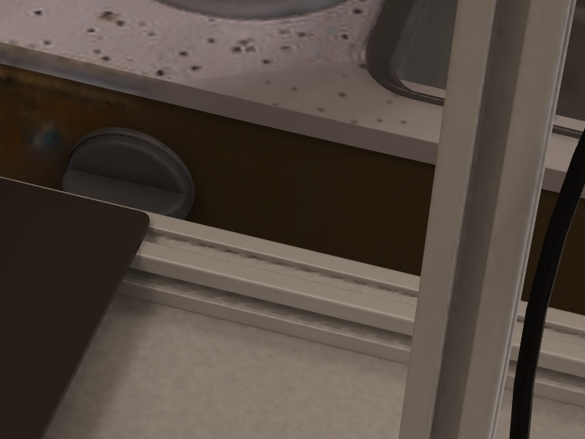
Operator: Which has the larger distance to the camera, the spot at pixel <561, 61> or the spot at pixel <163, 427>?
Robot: spot at pixel <163, 427>
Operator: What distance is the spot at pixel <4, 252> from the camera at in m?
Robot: 0.625
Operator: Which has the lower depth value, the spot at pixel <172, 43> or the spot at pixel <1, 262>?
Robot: spot at pixel <1, 262>
